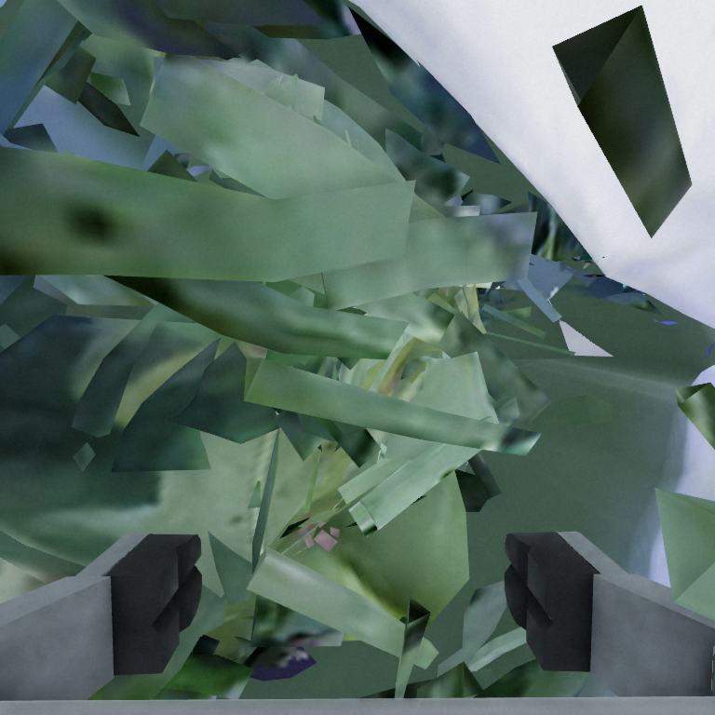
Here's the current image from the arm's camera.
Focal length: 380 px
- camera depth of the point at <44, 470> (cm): 8.2
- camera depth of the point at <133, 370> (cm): 7.9
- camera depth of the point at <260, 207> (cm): 4.1
